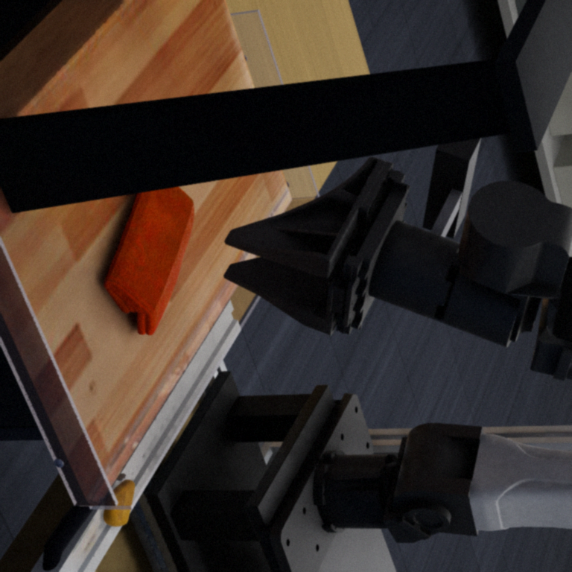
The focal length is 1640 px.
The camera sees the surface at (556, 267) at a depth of 106.9 cm.
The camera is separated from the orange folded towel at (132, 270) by 114.7 cm.
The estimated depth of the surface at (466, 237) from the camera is 107.4 cm.
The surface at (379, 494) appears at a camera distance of 134.8 cm.
